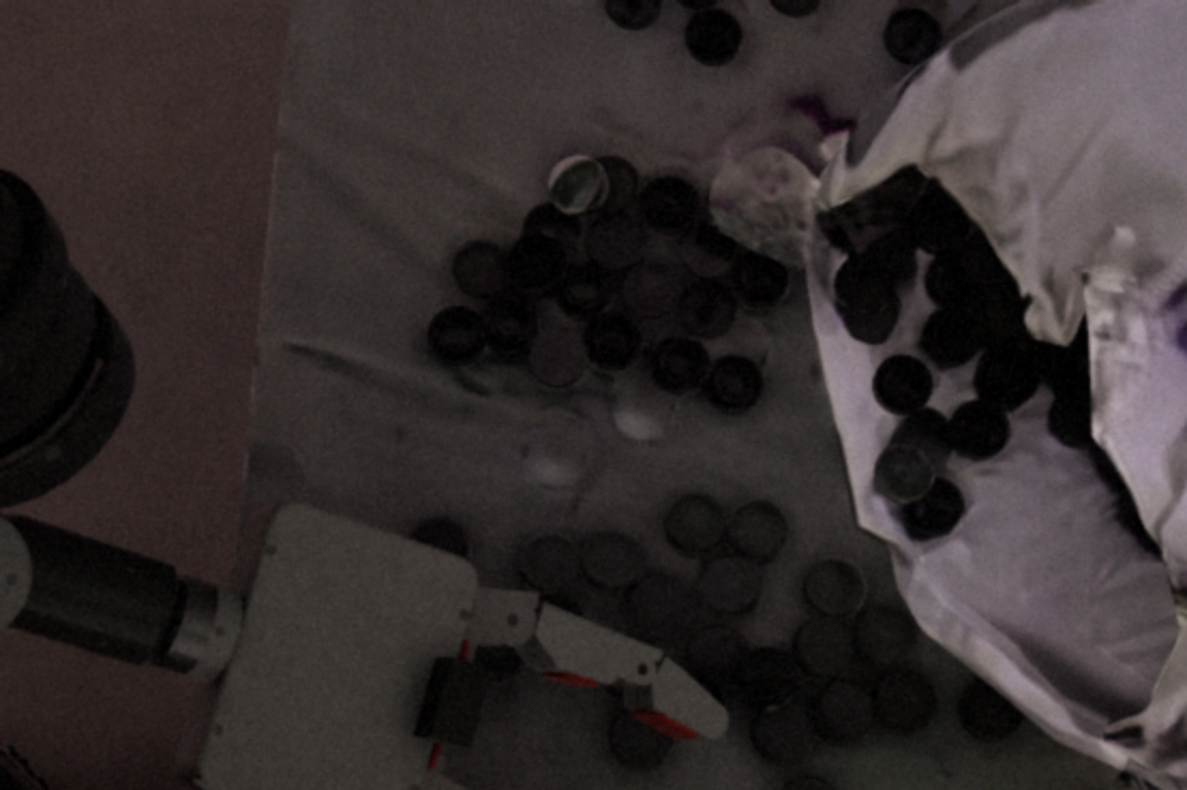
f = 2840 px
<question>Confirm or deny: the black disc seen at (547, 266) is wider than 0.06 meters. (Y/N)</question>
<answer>N</answer>
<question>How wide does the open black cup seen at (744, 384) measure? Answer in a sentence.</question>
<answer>The real-world width of the open black cup seen at (744, 384) is close to 0.03 meters.</answer>
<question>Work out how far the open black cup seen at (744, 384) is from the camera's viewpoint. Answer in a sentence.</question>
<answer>The picture puts the open black cup seen at (744, 384) at a depth of 1.61 meters.</answer>
